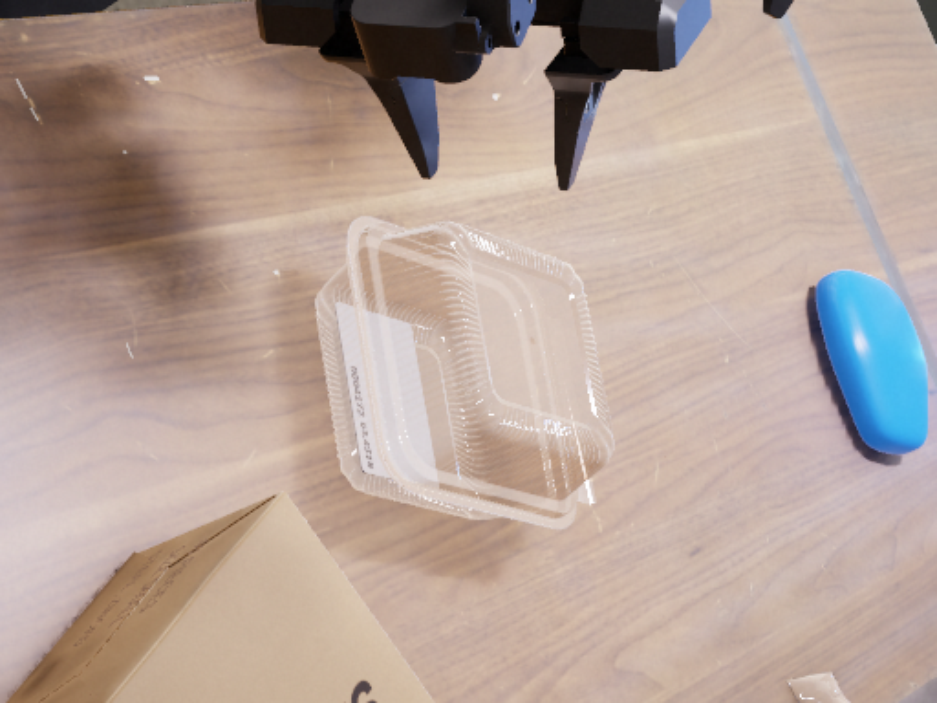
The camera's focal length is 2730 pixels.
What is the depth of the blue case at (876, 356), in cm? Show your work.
Physical size: about 11.6 cm
Edges: (848, 269), (908, 451)
Size in pixels = sqrt((908 - 848)^2 + (451 - 269)^2) = 192 px
Distance from the camera = focal length * physical size / size in pixels = 2730 * 11.6 / 192 = 164.9 cm
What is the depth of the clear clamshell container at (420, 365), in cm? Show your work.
Physical size: about 13.0 cm
Edges: (449, 514), (481, 231)
Size in pixels = sqrt((481 - 449)^2 + (514 - 231)^2) = 285 px
Distance from the camera = focal length * physical size / size in pixels = 2730 * 13.0 / 285 = 124.5 cm
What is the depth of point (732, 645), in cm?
144.8
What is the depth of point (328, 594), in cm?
107.3
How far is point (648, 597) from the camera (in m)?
1.40
